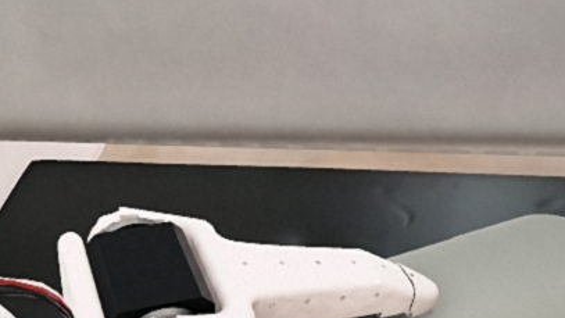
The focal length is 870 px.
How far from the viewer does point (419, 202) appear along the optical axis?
0.42 m

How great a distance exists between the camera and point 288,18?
1.356 feet

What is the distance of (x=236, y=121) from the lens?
0.46m

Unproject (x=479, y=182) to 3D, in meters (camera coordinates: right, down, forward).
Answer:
(0.093, 0.011, 0.424)

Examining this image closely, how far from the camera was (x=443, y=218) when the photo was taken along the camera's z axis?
0.41 meters

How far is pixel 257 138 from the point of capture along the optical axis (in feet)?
1.52

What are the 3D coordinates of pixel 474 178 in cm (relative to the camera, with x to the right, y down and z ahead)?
(9.1, 0.9, 42.7)

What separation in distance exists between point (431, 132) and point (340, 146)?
0.05 metres

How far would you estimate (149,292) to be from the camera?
0.19 meters

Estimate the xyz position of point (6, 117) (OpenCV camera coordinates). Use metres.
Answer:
(-0.157, -0.024, 0.489)

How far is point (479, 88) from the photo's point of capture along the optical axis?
41.8 centimetres

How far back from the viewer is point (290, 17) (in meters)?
0.41

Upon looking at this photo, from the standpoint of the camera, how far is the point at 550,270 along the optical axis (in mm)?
255

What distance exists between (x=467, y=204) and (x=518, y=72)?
6.4 centimetres
